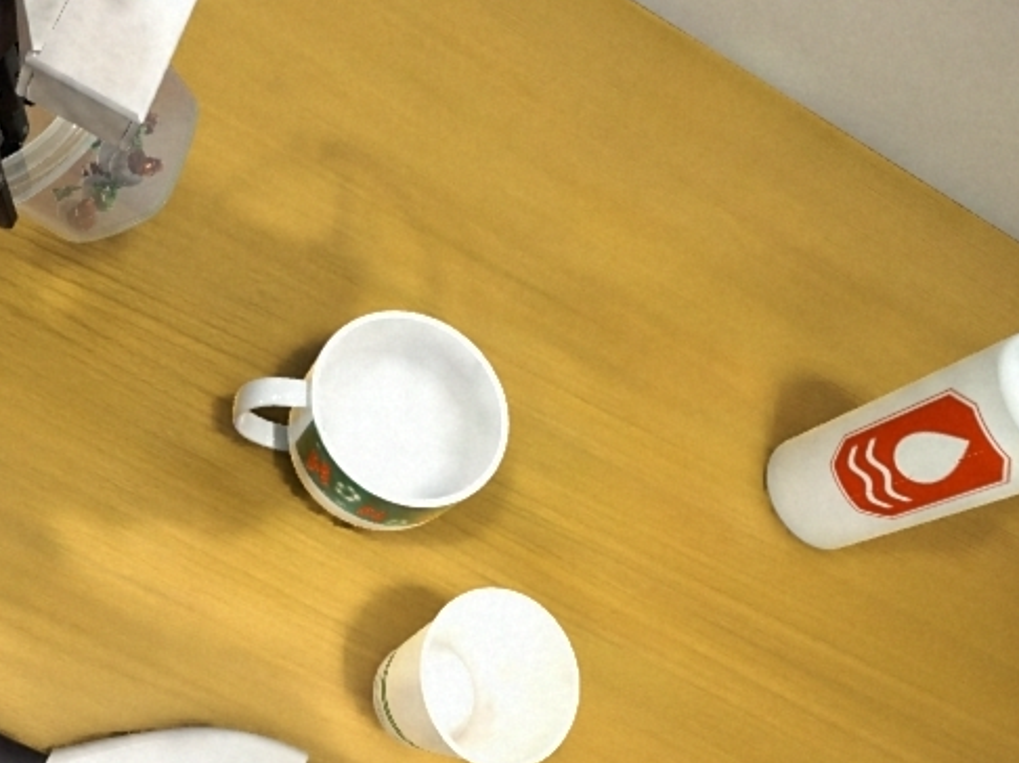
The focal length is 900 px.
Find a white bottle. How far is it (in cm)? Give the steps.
Location: (883, 485)
Edge pixels: (904, 385), (962, 511)
Apparent size = √((962 - 904)² + (511 - 385)²) = 139 px
Real size ≈ 8.9 cm
Distance from the camera = focal length · real size / apparent size = 900 · 8.9 / 139 = 57.6 cm
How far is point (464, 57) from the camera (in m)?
0.742
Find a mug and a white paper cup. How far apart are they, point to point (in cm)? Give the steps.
Mug: at (384, 420), depth ≈ 58.9 cm
White paper cup: at (468, 684), depth ≈ 54.6 cm
Difference across the image ≈ 17.0 cm
Depth difference = 58.9 - 54.6 = 4.3 cm
Straight-line distance = √(difference across the image² + depth difference²) = √(17.0² + 4.3²) = 17.5 cm
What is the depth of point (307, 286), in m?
0.614
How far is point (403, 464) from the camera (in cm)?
58.3
